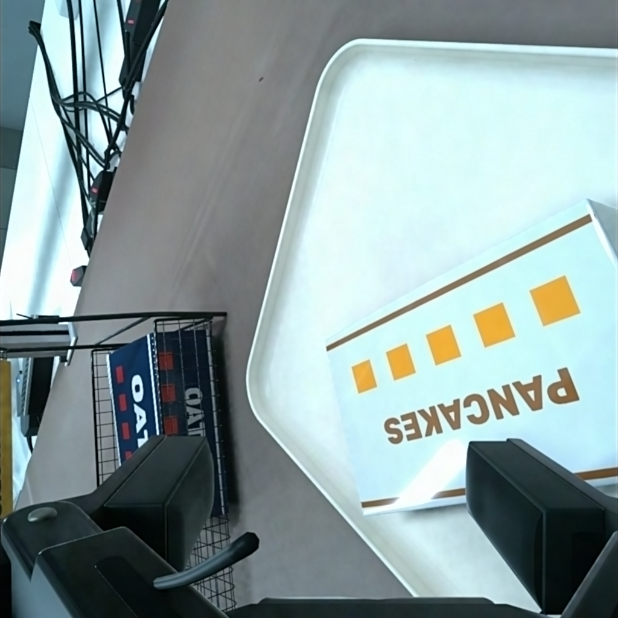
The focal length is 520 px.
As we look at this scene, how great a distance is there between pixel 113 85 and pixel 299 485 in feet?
2.178

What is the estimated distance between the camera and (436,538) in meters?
0.274

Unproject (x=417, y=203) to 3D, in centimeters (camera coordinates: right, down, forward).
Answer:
(6.0, -5.8, 28.7)

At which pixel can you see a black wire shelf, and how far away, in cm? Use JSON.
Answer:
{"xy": [188, 314], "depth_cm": 43.9}

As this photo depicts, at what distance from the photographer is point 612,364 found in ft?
0.574

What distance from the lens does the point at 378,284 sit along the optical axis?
12.19 inches

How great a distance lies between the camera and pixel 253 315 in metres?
0.427

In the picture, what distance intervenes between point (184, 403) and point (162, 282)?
19.5cm

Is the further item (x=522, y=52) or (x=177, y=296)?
(x=177, y=296)

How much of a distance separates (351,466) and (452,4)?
0.269 metres

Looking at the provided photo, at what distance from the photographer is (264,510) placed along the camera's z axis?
16.14 inches

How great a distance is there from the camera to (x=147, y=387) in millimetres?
437

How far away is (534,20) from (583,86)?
47mm

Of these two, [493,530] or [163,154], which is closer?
[493,530]

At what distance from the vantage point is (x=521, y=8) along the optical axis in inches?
9.62

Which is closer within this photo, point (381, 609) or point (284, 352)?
point (381, 609)

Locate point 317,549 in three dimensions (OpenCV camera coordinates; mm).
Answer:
(6, 165, 357)

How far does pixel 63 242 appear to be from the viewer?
39.25 inches
